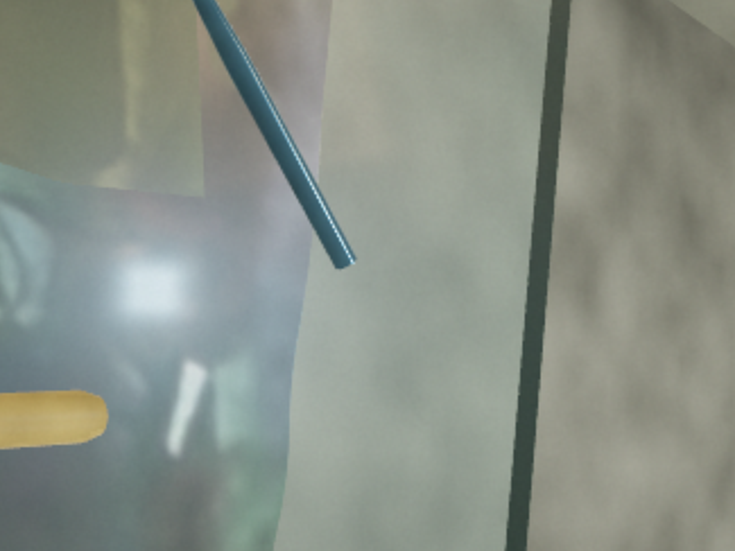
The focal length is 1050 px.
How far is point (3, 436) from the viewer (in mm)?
233

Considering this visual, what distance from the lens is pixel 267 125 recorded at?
1.005 feet

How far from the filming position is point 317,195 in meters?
0.315

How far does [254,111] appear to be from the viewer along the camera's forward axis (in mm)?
305

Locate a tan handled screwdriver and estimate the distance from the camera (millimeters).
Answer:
[71, 416], 244 millimeters

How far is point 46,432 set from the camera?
240 millimetres

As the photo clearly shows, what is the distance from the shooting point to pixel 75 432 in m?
0.246

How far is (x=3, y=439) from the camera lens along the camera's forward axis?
233 mm
